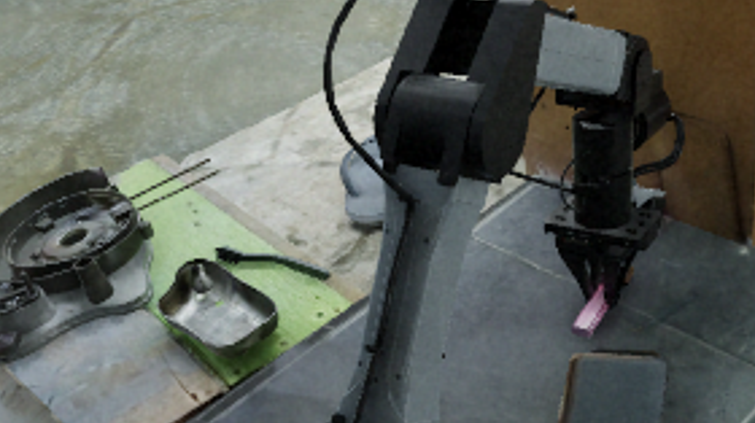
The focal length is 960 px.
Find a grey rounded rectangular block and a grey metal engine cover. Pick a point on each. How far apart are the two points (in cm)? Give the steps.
Grey rounded rectangular block: at (610, 416), depth ≈ 84.6 cm
Grey metal engine cover: at (63, 284), depth ≈ 114.4 cm
Offset in the image plane ≈ 61.4 cm
Depth offset = 114.4 - 84.6 = 29.8 cm
Total distance = √(offset in the image plane² + depth offset²) = √(61.4² + 29.8²) = 68.2 cm
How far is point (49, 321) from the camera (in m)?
1.118
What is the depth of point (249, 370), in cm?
100.9
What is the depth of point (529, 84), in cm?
67.0
